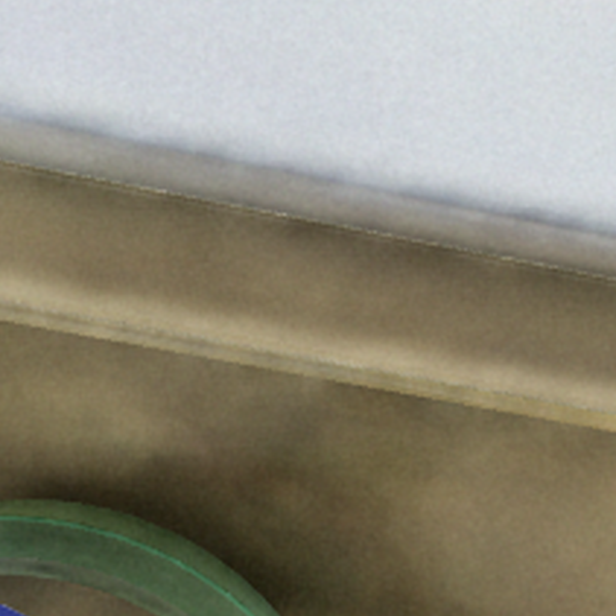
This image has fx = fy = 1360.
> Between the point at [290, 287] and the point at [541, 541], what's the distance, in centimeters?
9.5 centimeters
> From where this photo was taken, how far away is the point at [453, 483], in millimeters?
196 millimeters
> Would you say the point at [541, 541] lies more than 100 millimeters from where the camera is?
Yep
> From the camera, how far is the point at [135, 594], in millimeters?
168 millimeters
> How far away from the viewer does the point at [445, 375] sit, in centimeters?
11.6 centimeters
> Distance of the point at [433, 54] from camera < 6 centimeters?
Nope
